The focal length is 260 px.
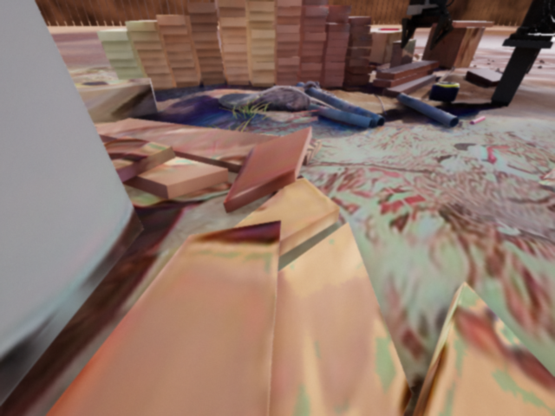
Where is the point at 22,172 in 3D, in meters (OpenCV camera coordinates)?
(-0.109, -0.015, 0.110)

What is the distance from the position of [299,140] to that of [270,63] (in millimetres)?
527

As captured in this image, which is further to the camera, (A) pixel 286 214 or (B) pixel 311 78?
(B) pixel 311 78

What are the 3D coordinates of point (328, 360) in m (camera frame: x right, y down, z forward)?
(0.026, 0.079, 0.133)

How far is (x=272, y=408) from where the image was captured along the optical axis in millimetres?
113

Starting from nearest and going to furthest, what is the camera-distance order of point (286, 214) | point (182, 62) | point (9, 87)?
point (9, 87) < point (286, 214) < point (182, 62)

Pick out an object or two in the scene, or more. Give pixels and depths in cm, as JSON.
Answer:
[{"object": "brown plank", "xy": [388, 73], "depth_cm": 77.0}, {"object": "scrap wood offcut", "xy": [273, 171], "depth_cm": 28.4}]

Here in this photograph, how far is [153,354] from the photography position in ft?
0.366

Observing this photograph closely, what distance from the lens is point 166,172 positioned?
0.973ft

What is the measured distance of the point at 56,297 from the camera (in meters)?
0.130

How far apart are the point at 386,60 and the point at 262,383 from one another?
1453 mm

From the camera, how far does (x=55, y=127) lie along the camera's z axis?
0.400 ft

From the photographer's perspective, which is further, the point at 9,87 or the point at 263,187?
the point at 263,187

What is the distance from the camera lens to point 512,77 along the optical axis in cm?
62.4

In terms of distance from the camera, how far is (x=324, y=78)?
802 mm

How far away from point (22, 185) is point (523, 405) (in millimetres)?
254

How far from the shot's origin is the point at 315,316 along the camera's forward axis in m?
0.152

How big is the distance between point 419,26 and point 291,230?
3.196ft
